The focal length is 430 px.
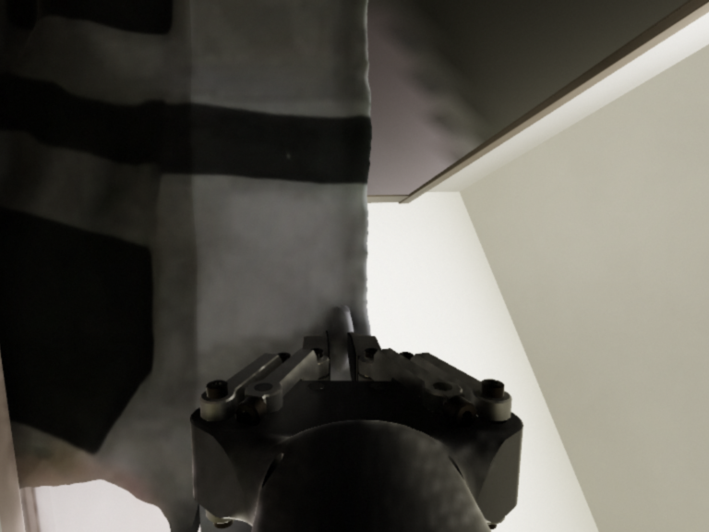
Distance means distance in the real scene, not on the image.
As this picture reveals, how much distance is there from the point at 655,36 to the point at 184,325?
1.562 meters

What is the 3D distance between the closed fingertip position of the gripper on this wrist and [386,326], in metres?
1.471

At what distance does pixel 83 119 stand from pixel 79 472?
7.75 inches

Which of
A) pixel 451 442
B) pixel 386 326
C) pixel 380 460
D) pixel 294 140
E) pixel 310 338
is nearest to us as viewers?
pixel 380 460

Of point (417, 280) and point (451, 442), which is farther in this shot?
point (417, 280)

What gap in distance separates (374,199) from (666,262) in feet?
3.712

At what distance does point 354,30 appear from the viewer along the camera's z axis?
0.720ft

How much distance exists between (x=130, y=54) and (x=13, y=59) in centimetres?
8.9

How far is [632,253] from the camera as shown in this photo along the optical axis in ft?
6.096

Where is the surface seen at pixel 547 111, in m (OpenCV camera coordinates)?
(0.647, -0.527, 1.550)

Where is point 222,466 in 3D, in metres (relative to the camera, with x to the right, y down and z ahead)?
(-0.034, 0.051, 0.107)

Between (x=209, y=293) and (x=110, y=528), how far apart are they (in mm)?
222

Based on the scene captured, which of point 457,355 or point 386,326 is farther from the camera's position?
point 457,355

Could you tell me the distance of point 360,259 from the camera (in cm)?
22.8

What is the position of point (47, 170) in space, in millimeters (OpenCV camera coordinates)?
(-174, -54, 226)

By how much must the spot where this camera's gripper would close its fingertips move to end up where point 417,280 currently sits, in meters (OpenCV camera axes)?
(0.274, 0.024, 1.668)

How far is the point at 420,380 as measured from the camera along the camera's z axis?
5.26 inches

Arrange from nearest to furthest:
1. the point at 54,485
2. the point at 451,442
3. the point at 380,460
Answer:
the point at 380,460
the point at 451,442
the point at 54,485

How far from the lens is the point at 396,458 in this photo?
82mm

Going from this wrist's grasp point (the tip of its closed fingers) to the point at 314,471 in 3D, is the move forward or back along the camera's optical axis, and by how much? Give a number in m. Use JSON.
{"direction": "back", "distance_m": 0.157}

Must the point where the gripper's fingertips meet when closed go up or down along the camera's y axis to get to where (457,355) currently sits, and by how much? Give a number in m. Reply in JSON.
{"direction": "down", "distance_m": 0.341}

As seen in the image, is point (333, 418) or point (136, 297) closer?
point (333, 418)

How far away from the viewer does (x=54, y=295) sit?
8.94 inches

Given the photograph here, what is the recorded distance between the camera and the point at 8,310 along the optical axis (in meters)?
0.224

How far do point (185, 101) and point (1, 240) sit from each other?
0.138 m

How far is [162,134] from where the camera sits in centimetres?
21.0

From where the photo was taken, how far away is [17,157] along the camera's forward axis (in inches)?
9.27
